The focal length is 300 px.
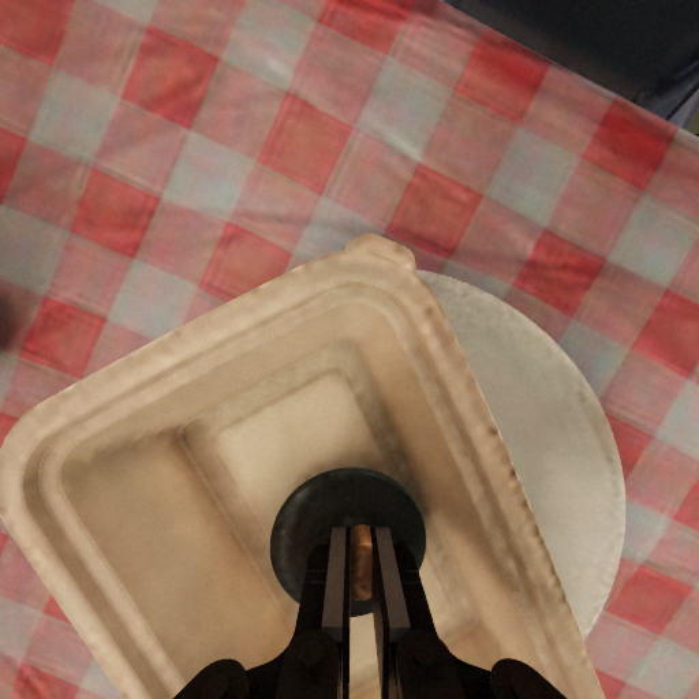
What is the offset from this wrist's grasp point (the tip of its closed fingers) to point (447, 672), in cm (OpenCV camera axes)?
(1.6, -0.8, -4.1)

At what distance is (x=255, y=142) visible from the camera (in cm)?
12.7

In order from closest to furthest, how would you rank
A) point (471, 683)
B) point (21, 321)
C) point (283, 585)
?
1. point (471, 683)
2. point (283, 585)
3. point (21, 321)

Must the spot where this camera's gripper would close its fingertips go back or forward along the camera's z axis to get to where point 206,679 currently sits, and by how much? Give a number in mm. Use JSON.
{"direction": "back", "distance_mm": 43}

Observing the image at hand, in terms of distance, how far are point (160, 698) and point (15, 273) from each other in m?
0.169

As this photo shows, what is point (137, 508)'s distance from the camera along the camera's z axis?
0.311 feet

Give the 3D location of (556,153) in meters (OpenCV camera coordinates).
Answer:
(0.089, -0.084, 0.127)

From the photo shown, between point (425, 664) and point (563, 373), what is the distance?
0.333 ft

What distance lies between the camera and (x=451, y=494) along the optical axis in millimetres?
99

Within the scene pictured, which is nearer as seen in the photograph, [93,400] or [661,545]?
[93,400]

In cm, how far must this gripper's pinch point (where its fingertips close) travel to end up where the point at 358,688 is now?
8.1

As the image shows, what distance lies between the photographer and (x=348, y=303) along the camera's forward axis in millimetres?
81

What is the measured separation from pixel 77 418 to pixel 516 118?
188mm

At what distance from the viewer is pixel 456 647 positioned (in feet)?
0.420

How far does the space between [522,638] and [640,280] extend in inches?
5.89

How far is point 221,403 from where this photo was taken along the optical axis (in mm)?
117

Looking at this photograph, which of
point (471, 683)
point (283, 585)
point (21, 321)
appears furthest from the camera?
point (21, 321)

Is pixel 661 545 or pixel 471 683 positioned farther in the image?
pixel 661 545

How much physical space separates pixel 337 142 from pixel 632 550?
0.237m

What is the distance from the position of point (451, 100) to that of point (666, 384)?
0.525 feet

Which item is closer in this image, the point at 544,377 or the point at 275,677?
the point at 275,677

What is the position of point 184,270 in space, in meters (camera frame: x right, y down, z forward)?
(-0.073, -0.035, 0.132)

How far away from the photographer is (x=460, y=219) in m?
0.130

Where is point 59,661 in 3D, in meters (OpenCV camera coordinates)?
(-0.148, 0.159, 0.151)

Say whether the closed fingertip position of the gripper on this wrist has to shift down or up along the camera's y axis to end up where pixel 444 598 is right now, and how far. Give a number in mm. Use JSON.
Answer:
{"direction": "down", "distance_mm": 34}

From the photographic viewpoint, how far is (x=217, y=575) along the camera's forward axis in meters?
0.108

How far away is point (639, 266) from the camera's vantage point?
0.434ft
